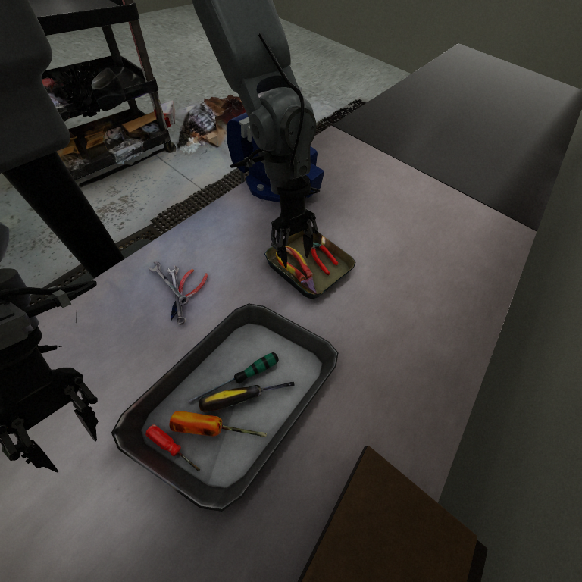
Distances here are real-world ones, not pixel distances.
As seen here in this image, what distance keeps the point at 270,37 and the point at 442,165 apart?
0.93 meters

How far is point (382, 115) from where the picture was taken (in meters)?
1.24

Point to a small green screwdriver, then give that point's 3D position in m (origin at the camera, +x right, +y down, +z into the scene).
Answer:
(264, 366), at (-0.055, 0.154, 0.566)

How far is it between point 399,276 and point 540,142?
117.9 cm

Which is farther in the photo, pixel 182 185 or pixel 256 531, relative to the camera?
pixel 182 185

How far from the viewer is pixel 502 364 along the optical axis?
0.91 meters

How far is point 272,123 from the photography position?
0.42 m

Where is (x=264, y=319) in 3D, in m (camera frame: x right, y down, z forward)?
(-0.059, 0.064, 0.629)

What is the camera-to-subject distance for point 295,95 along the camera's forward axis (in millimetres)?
418

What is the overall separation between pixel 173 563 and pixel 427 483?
44.6cm

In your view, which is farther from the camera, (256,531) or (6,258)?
(6,258)

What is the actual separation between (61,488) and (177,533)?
8.13 inches

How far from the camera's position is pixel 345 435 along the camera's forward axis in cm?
54.4

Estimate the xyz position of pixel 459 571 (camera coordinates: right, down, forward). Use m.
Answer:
(0.247, 0.411, 0.407)

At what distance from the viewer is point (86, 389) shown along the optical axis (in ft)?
1.19

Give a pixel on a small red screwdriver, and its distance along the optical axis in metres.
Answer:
(165,445), 0.482 metres

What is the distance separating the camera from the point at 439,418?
581 mm

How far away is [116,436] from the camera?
45.8 cm

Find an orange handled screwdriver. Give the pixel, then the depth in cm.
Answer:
(185, 419), 48.9 cm

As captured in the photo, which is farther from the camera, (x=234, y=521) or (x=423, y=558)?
(x=234, y=521)
